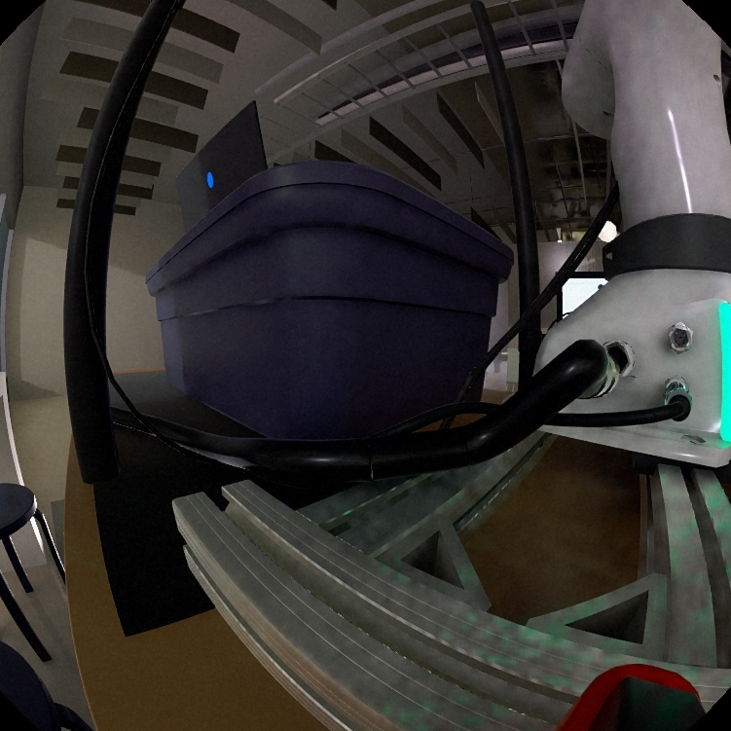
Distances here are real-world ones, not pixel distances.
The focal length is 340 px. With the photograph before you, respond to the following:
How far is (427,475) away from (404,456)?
0.03m

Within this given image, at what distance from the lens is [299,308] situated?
238 mm

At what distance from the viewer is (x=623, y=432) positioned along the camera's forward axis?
0.14 metres

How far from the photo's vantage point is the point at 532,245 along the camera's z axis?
1.401 feet

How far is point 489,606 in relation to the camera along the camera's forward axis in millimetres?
65

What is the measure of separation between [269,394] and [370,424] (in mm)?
90

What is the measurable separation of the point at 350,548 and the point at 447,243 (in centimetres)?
27.0

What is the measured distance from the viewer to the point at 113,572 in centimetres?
9.6

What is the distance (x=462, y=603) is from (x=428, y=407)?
28.5 cm

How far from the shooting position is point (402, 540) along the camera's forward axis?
9.9 cm

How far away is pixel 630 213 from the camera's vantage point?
0.552ft

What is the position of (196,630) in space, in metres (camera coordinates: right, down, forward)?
(-0.059, 0.093, 0.081)

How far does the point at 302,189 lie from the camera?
0.20 meters

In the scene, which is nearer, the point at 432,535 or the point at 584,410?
the point at 432,535

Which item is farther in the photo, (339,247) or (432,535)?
(339,247)

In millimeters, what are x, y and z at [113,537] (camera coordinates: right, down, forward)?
(-127, 87, 119)

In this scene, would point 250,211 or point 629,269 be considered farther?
point 250,211
